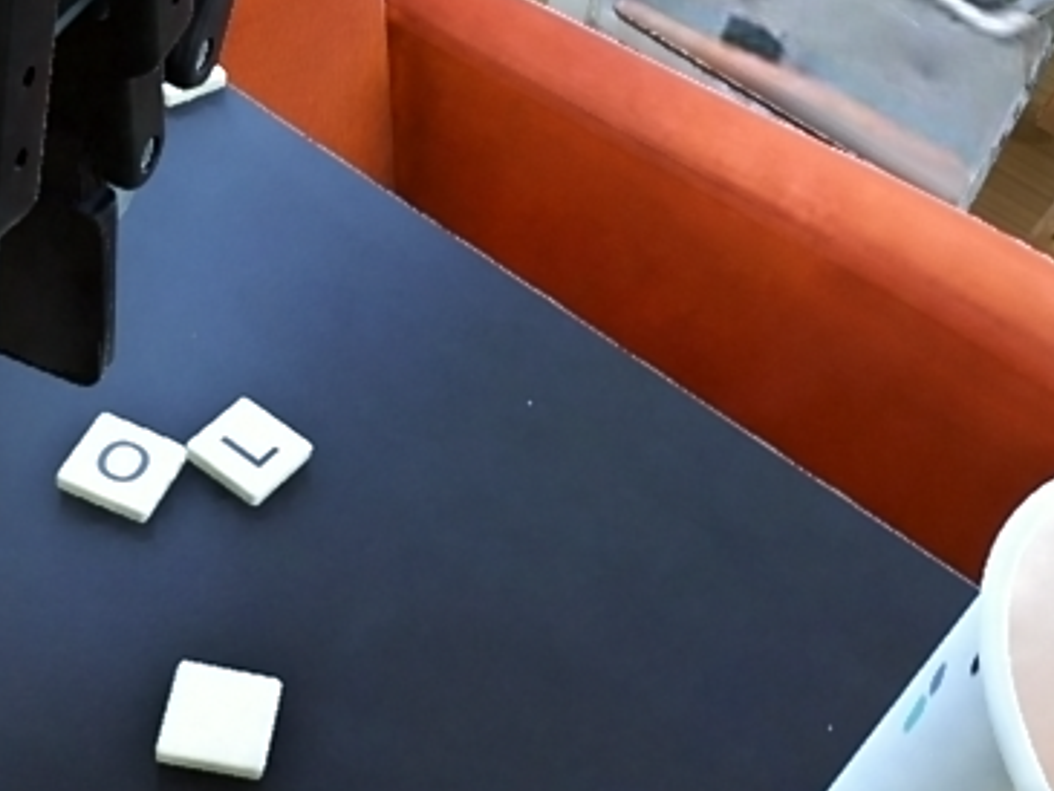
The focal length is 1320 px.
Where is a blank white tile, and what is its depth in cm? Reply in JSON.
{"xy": [200, 728], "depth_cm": 23.5}
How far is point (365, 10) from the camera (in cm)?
81.6
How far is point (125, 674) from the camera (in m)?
0.243
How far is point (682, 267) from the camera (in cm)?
85.8
